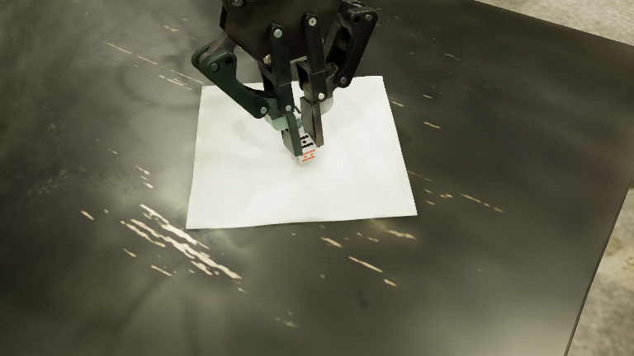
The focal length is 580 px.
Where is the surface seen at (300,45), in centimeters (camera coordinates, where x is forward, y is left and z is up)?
(39.0, 1.1, 8.9)

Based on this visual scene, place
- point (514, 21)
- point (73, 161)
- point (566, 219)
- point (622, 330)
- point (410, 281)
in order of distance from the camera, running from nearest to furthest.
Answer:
point (410, 281), point (566, 219), point (73, 161), point (514, 21), point (622, 330)

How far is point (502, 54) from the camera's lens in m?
0.556

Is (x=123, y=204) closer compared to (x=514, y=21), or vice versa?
(x=123, y=204)

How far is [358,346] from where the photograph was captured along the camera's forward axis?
1.161 feet

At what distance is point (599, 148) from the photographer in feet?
1.533

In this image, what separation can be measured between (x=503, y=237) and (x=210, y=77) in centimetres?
22.8

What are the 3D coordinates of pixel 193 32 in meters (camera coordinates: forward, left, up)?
(0.591, 0.125, 0.148)

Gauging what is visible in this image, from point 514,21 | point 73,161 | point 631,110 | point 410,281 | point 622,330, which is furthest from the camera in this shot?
point 622,330

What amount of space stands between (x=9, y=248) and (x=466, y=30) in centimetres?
45.3

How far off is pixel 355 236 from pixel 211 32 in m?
0.293

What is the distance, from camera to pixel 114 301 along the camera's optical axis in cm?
37.8

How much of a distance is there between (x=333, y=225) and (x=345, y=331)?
84mm

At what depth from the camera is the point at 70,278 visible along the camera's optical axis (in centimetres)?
39.1

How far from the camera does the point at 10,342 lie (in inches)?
14.15

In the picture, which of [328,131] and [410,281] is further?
[328,131]

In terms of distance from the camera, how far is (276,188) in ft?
1.447

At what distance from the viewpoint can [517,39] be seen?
22.54 inches

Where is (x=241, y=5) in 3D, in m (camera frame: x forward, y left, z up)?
(0.360, 0.047, 0.107)

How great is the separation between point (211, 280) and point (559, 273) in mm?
231

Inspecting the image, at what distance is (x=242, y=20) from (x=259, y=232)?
0.147 meters

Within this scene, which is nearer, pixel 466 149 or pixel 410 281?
pixel 410 281

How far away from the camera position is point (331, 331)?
36.1 cm
